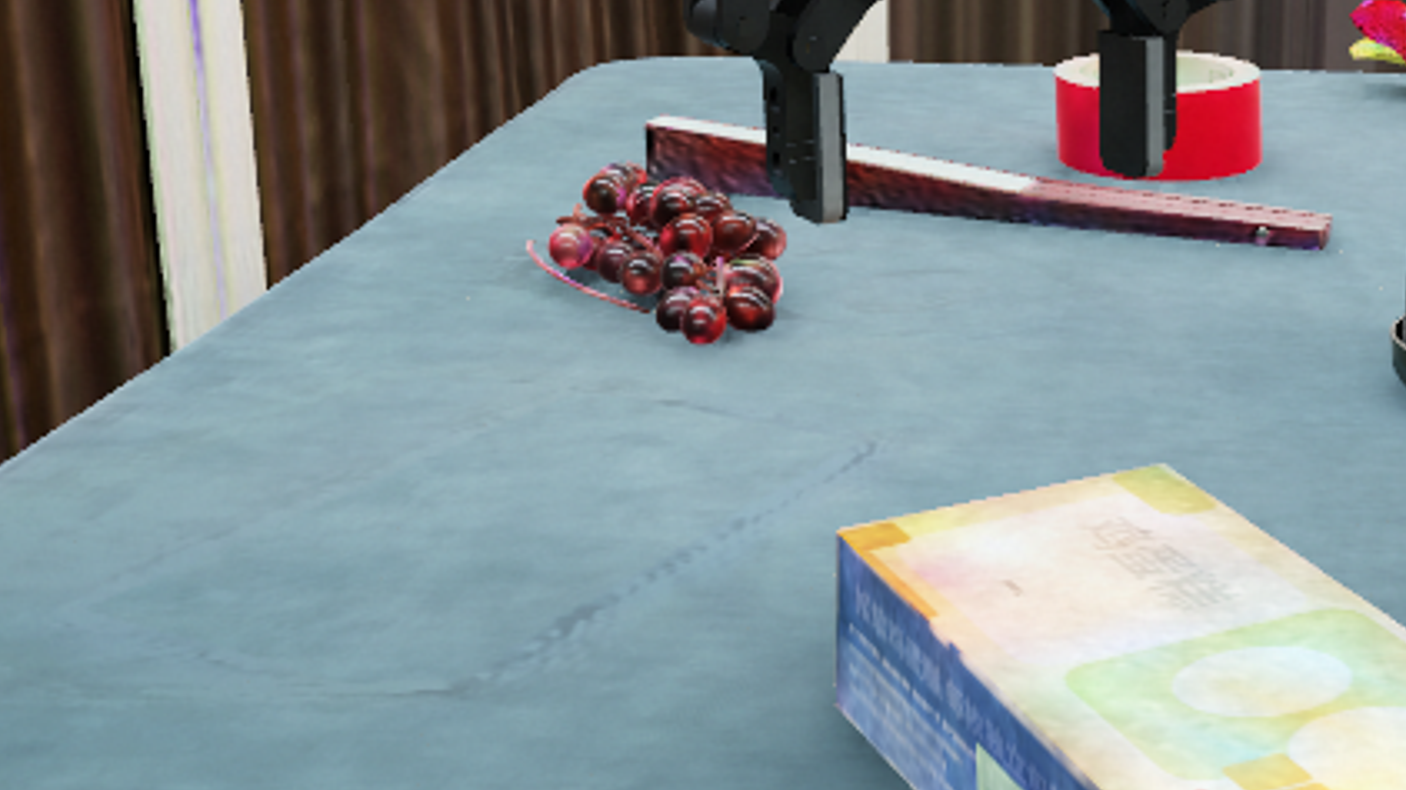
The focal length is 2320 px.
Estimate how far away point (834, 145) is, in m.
0.563
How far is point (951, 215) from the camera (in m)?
1.034
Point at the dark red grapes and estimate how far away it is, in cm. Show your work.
Pixel: (707, 235)
Opposite edges: (654, 292), (706, 188)
Size in the image = sqrt((706 - 654)**2 + (292 - 188)**2) = 116 px
Actual size ~ 4.7 cm
Distance = focal length * actual size / size in the image = 2320 * 4.7 / 116 = 94.0 cm
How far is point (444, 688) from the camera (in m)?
0.591
